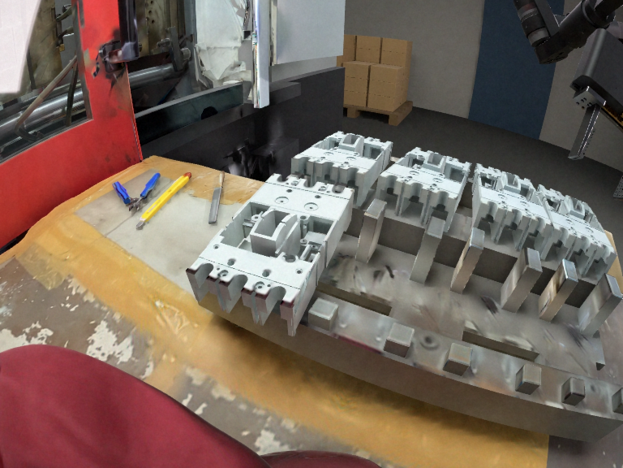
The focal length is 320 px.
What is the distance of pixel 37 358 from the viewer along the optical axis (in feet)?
0.338

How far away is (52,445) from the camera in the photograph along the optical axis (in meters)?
0.079

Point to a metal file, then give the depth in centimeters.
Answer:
(221, 179), 47.9 centimeters

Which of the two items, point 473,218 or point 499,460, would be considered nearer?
point 499,460

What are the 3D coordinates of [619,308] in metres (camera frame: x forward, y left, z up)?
(0.276, -0.406, -0.098)

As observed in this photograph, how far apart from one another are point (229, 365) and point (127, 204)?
32.7cm

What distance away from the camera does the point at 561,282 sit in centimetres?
20.7

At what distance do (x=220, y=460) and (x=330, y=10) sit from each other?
1444mm

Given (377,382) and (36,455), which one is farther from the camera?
(377,382)

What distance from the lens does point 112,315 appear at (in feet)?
0.905

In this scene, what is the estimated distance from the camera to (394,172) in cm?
29.8

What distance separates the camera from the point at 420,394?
0.610 ft

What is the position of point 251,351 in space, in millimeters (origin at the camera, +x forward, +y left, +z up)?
(255, 50, -99)

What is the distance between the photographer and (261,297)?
17.7 centimetres

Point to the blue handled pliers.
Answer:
(153, 179)

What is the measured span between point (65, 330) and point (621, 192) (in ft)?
1.981

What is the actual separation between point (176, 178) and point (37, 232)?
0.253m

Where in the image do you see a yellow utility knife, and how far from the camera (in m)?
(150, 210), 0.400 m

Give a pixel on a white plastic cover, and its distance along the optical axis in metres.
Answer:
(418, 172), 0.304 metres

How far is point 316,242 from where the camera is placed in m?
0.231

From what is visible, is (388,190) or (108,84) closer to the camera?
(388,190)
